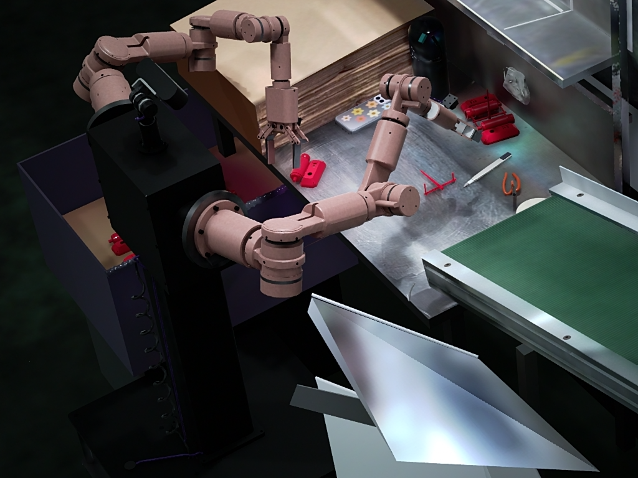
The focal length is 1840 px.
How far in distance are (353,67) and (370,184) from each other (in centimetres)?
70.2

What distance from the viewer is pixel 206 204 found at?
12.429ft

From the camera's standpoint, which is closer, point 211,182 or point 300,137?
point 211,182

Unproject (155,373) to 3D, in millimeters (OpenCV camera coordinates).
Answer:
(-415, 341, 4672)

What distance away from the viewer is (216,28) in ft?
14.310

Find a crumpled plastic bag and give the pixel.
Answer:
[514,86]

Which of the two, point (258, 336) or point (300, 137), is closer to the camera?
point (300, 137)

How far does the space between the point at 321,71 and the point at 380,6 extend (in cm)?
27.8

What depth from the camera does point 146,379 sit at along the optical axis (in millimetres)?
4659

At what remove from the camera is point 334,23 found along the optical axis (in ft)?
15.082

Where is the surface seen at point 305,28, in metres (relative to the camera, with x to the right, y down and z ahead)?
(-0.033, -0.525, 4.599)

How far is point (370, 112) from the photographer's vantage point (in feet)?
14.959

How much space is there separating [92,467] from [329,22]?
4.195ft

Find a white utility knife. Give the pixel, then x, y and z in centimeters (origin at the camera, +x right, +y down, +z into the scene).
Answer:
[481, 174], at (38.2, -15.2, 433.3)

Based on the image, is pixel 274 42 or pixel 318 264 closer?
pixel 274 42

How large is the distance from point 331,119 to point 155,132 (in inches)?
31.01

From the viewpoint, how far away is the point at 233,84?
447.2cm

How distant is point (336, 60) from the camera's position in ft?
14.699

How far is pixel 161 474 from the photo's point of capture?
440.5cm
